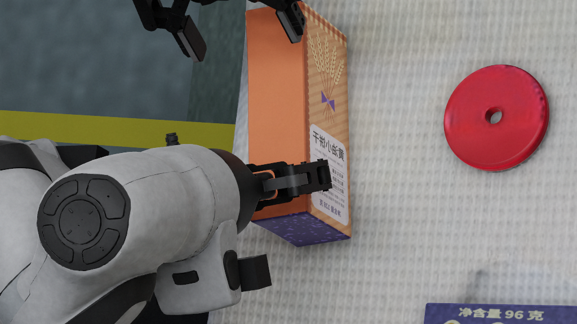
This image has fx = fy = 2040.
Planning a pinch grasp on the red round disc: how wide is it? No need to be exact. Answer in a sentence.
The red round disc is approximately 0.1 meters in width.
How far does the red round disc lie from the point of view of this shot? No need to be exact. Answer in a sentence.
The depth at the red round disc is 1.7 meters.
